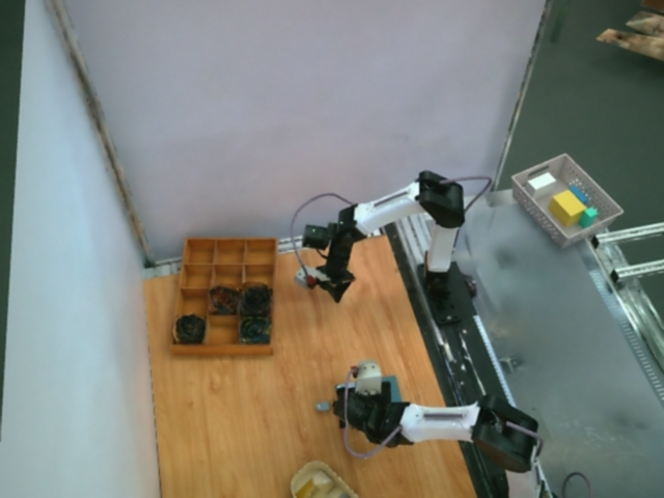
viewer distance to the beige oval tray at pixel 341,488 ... 5 feet
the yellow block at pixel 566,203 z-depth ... 7 feet
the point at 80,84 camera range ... 5 feet
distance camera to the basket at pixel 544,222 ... 7 feet
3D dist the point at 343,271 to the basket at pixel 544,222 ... 2 feet
